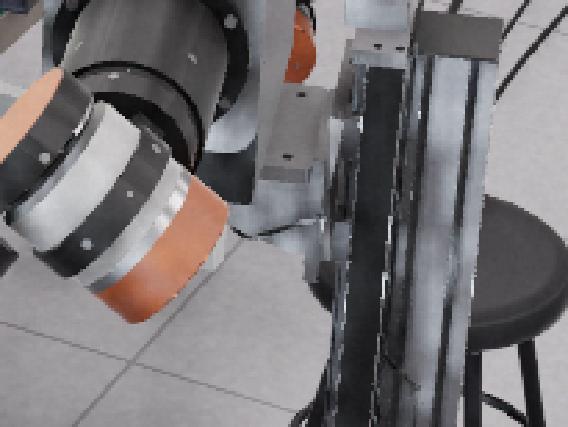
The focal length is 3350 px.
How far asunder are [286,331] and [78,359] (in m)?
0.298

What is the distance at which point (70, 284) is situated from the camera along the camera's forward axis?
15.327 feet

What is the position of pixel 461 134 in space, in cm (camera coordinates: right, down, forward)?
(15.8, -7.0, 300.5)

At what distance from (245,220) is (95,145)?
1.710ft

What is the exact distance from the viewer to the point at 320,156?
3.008m

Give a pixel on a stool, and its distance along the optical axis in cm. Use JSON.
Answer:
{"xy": [519, 306], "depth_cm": 382.5}

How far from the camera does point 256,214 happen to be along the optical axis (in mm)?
3044

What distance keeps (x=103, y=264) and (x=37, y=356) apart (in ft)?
6.449

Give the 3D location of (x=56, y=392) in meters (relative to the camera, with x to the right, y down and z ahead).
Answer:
(-0.302, 0.237, 4.440)

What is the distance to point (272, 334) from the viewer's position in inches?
180.99

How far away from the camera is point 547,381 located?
454.3 centimetres

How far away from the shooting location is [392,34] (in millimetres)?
2969

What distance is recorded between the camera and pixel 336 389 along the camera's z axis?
123.06 inches

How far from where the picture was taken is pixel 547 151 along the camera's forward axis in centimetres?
508.3
